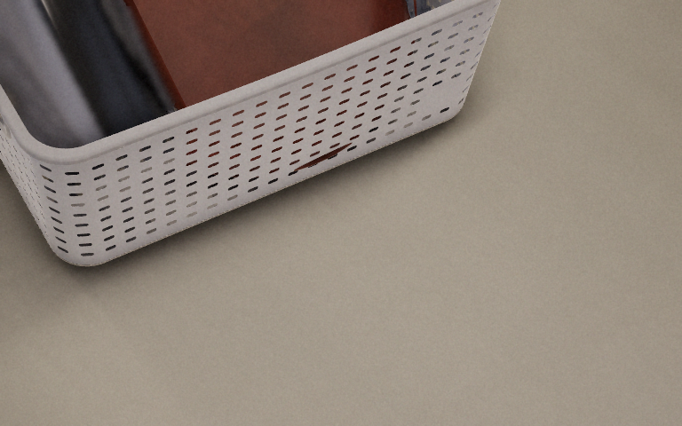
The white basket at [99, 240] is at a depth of 0.76 m.
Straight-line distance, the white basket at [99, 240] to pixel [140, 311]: 0.03 m.
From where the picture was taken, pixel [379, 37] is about 0.74 m away.
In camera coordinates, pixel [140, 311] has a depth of 0.77 m.
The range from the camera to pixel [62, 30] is 0.73 m.
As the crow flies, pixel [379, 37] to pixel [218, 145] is 0.07 m.
